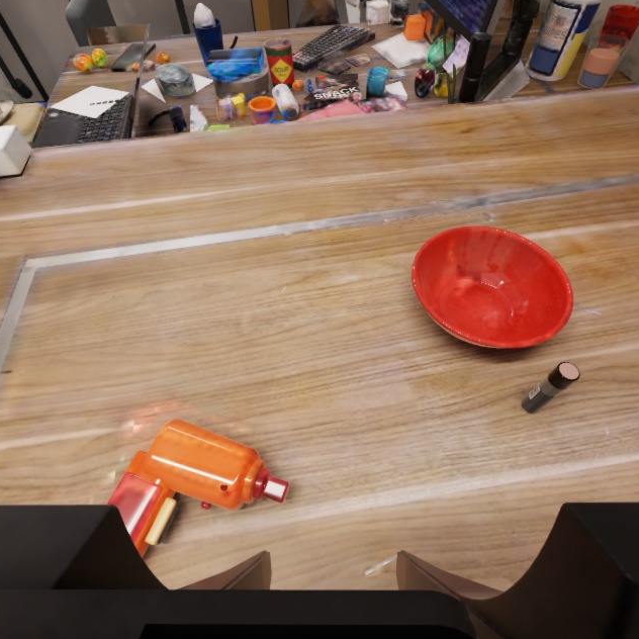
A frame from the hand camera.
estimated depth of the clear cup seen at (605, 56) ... 35.6 in.
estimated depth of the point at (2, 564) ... 1.6 in.
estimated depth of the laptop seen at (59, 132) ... 34.1 in.
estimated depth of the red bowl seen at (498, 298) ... 18.0 in.
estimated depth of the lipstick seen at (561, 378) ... 12.7 in.
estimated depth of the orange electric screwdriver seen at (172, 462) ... 12.5 in.
